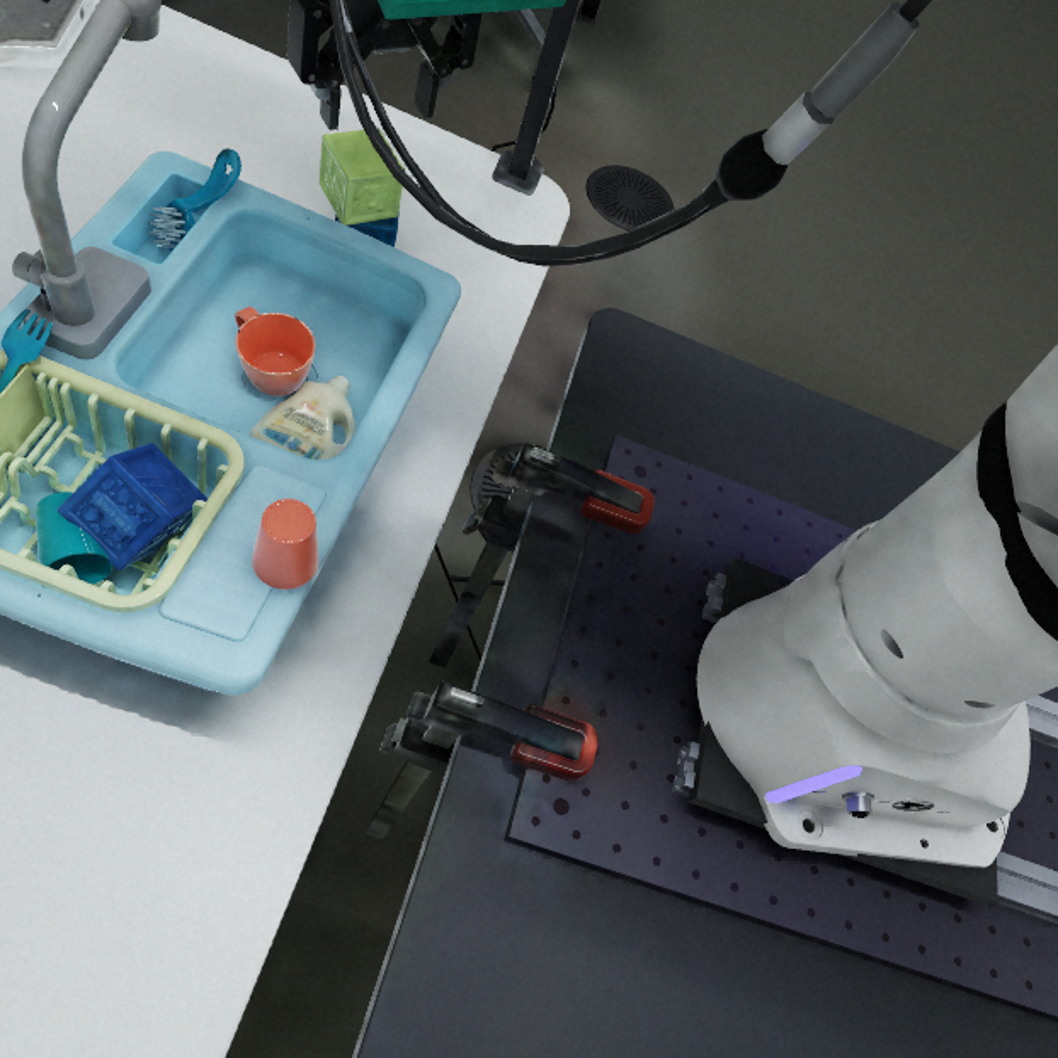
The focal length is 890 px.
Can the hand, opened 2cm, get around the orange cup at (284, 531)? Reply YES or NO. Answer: NO.
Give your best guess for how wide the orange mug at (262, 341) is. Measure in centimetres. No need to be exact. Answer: 6cm.
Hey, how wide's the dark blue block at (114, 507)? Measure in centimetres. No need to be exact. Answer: 7cm.
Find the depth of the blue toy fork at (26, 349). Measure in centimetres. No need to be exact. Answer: 58cm.
